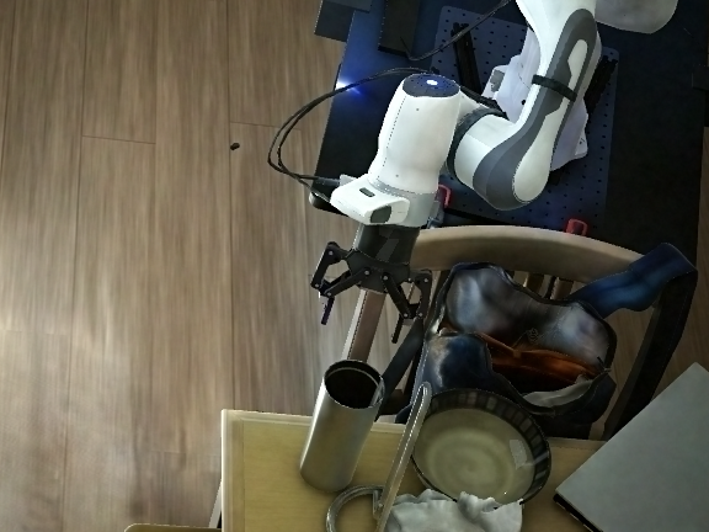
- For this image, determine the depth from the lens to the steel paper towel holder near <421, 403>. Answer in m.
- ~2.48 metres
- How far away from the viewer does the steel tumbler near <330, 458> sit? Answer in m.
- ~2.64 metres
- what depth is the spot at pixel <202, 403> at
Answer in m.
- ~3.72 metres
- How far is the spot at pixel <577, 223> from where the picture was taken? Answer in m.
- ~3.07 metres
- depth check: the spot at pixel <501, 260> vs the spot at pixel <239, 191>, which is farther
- the spot at pixel <239, 191>
